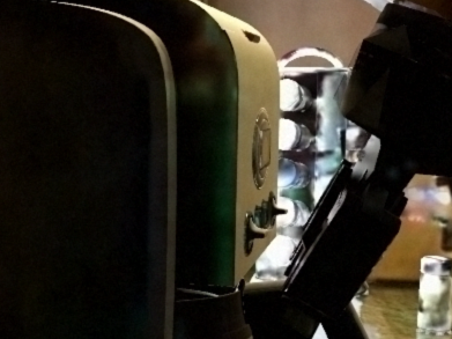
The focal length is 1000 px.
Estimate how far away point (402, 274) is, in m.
1.589
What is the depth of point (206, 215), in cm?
42.2
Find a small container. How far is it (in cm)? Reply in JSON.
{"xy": [437, 273], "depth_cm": 126.4}
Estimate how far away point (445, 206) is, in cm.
157.1
